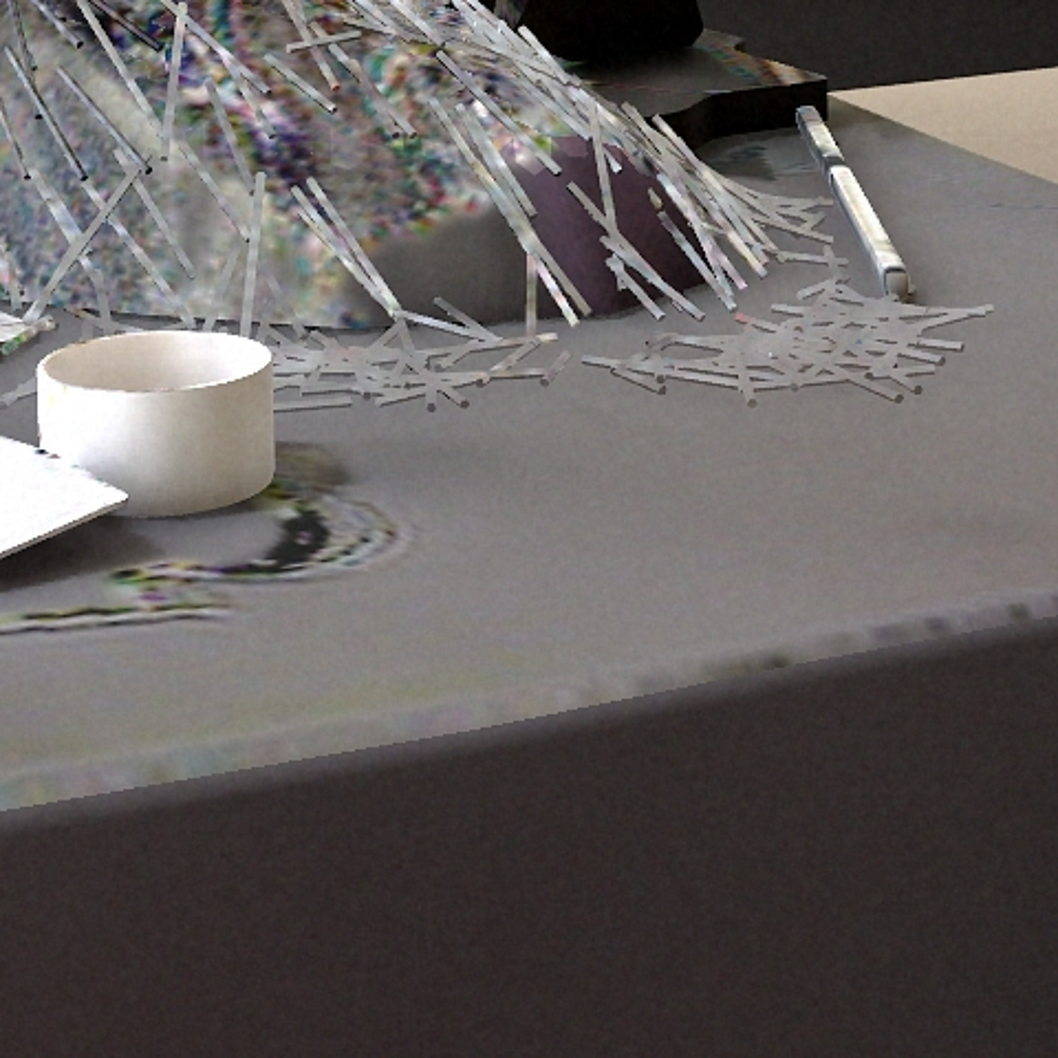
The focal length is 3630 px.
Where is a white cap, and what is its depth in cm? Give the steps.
Pixel: (212, 437)
Edge pixels: (39, 426), (273, 421)
Size in pixels = √((273 − 39)² + (426 − 421)²) = 234 px
True size ≈ 3.7 cm
Distance from the camera = focal length × true size / size in pixels = 3630 × 3.7 / 234 = 57.4 cm
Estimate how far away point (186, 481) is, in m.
0.573
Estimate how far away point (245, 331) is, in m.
0.660
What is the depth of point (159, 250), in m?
0.691
